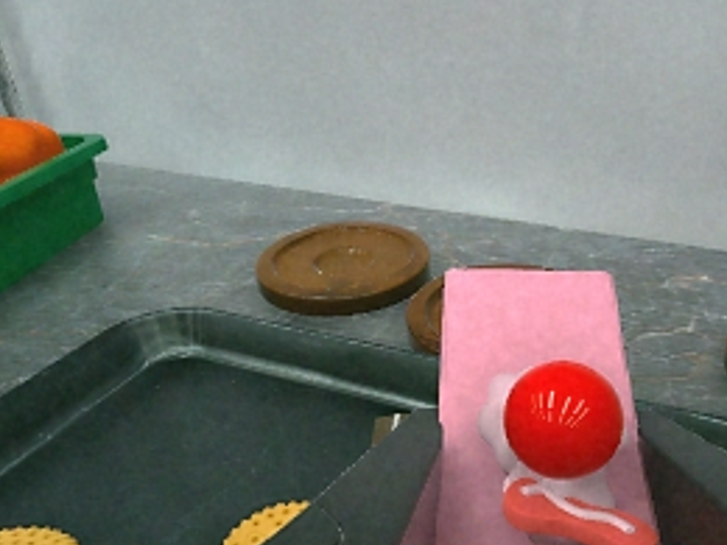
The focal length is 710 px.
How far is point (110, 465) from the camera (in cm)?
30.4
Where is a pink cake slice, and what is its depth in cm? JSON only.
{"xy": [546, 350], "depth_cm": 10.4}
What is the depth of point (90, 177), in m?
0.520
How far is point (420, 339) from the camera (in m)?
0.364
